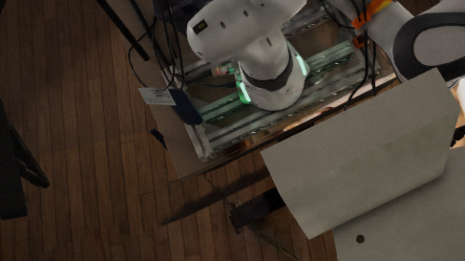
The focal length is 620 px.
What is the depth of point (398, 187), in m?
0.579
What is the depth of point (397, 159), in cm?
49.4
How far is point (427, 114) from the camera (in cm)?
45.1
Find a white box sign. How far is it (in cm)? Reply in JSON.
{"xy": [388, 134], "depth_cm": 45.1}
